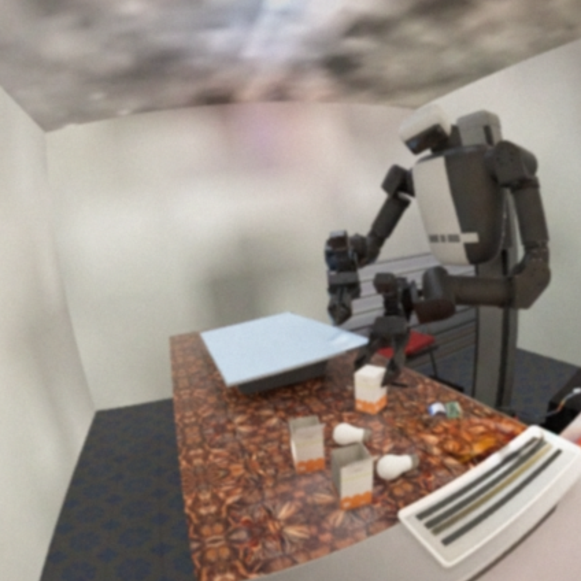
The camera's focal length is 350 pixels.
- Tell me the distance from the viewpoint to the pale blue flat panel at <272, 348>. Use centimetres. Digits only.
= 99.8
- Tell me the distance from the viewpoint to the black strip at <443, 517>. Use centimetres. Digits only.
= 38.3
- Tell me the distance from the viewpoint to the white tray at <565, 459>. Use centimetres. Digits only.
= 41.4
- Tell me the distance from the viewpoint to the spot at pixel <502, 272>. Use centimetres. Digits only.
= 102.4
